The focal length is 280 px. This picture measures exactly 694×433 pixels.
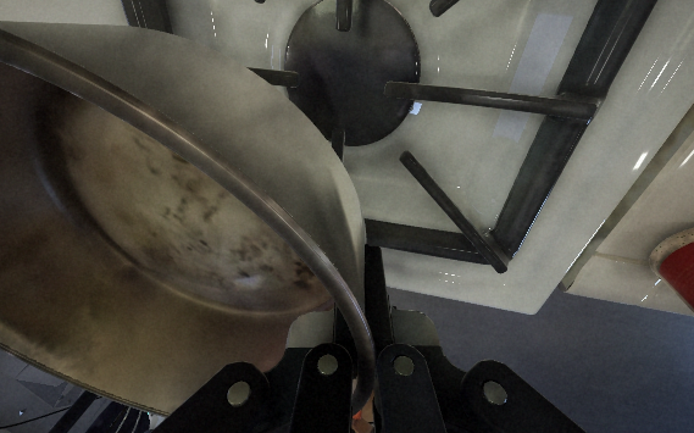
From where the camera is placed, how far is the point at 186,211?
12.9 cm

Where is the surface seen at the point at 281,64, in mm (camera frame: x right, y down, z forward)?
(-44, -101, 186)

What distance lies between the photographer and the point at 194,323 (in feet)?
0.528

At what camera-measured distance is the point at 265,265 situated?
14.0 centimetres

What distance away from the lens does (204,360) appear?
0.149 meters

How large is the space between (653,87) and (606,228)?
9.0cm

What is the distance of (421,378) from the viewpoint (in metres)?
0.060

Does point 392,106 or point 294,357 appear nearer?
point 294,357

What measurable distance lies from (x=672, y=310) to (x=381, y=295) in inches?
10.40

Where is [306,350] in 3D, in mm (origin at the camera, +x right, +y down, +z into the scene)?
(-10, 34, 71)

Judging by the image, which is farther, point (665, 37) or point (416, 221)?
point (416, 221)

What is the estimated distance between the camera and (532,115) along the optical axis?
0.532 feet

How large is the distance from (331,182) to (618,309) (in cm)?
193.2

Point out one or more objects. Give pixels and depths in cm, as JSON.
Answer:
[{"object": "burner grate", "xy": [605, 46], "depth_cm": 12.9}]

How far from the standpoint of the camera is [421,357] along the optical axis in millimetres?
64

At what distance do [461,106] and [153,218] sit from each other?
0.194 meters

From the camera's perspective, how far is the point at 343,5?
12.2 cm

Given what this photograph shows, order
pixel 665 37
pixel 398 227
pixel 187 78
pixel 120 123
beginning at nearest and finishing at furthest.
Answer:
1. pixel 187 78
2. pixel 120 123
3. pixel 665 37
4. pixel 398 227
